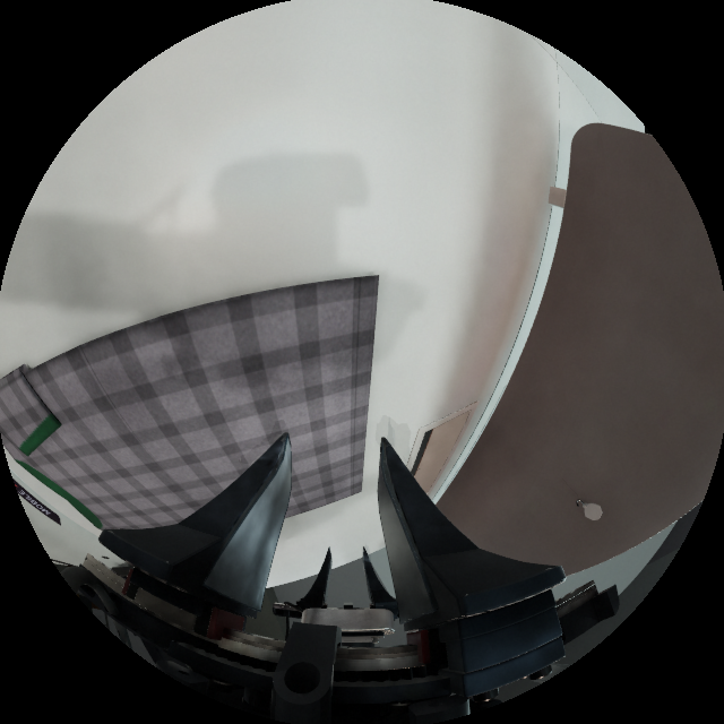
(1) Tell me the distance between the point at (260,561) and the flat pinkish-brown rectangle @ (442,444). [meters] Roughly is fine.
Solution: Approximately 0.37 m
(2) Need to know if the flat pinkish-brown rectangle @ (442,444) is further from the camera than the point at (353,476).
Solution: Yes
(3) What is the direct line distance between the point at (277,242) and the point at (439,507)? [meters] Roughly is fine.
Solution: Approximately 0.70 m
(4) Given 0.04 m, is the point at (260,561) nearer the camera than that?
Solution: No
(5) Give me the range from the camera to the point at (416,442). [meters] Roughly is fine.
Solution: Approximately 0.34 m
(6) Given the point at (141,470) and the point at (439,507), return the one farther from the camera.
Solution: The point at (439,507)
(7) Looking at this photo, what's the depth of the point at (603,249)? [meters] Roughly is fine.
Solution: Approximately 0.15 m
